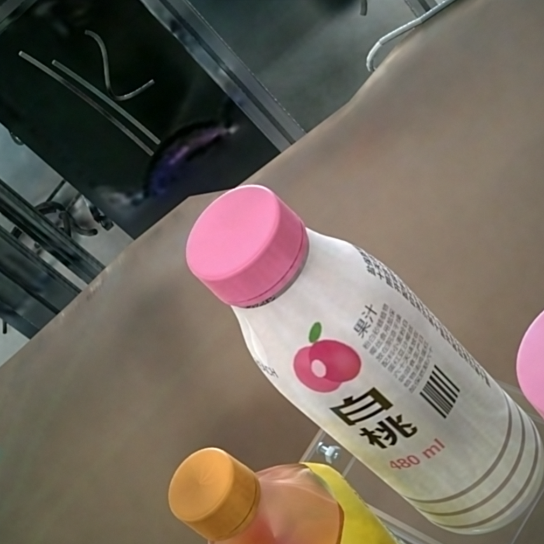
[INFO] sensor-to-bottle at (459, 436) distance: 498 millimeters
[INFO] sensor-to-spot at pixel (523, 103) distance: 903 millimeters
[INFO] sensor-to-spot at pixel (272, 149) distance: 2012 millimeters
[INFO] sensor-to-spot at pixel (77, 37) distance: 1784 millimeters
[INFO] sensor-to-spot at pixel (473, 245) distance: 859 millimeters
